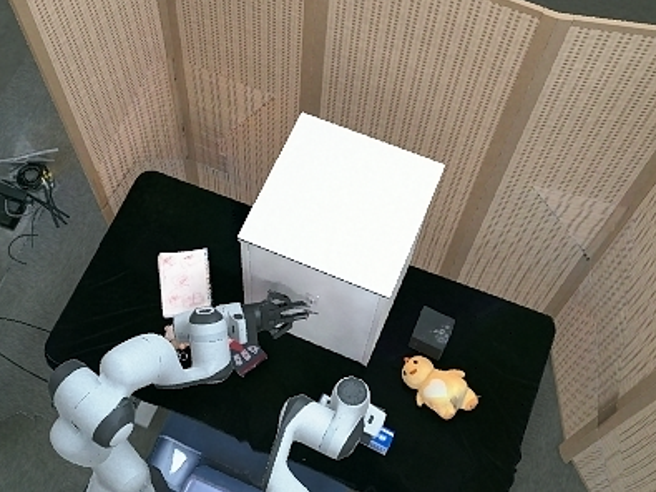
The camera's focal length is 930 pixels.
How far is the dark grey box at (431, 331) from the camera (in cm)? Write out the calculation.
Real span ≈ 12.3 cm
Edge pixels: (422, 352), (440, 314)
Span in the image = sqrt((440 - 422)^2 + (352 - 314)^2) = 42 px
Distance from the camera = focal length * real span / span in the image = 930 * 12.3 / 42 = 272.4 cm
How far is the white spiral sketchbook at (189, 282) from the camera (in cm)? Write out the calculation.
Real span ≈ 15.2 cm
Edge pixels: (161, 285), (210, 280)
Span in the image = sqrt((210 - 161)^2 + (285 - 280)^2) = 49 px
Distance from the camera = focal length * real span / span in the image = 930 * 15.2 / 49 = 288.5 cm
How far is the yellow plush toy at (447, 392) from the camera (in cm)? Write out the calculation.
Real span ≈ 22.8 cm
Edge pixels: (402, 376), (478, 403)
Span in the image = sqrt((478 - 402)^2 + (403 - 376)^2) = 81 px
Distance from the camera = focal length * real span / span in the image = 930 * 22.8 / 81 = 261.8 cm
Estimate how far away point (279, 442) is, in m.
2.019
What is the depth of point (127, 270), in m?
2.891
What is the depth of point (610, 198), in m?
2.690
